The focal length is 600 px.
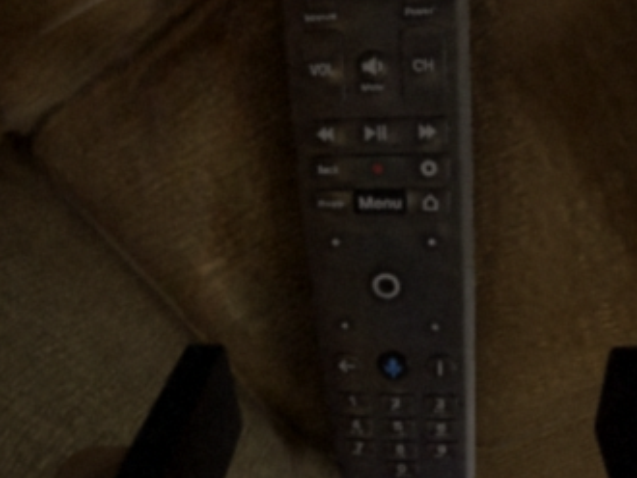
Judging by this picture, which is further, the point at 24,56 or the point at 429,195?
the point at 24,56

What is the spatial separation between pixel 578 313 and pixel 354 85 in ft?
0.334

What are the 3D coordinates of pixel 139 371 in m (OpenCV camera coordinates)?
(-0.057, 0.041, 0.181)

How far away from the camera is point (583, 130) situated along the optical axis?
5.91 inches

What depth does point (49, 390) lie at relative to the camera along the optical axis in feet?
0.505

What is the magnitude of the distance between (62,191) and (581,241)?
0.586 ft

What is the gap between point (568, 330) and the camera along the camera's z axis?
0.182 meters

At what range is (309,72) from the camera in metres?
0.144

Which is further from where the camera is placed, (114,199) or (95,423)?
(114,199)

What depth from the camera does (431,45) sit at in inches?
5.28

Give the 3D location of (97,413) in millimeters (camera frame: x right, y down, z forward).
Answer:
(-63, 49, 158)

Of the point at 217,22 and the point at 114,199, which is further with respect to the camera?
the point at 114,199

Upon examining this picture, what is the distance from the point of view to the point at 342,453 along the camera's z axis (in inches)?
7.54

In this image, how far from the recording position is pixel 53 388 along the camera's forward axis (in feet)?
0.508

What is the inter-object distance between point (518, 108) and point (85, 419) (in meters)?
0.146

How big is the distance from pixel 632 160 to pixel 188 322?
0.157 metres

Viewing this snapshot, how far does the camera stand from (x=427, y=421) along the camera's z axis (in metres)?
0.177
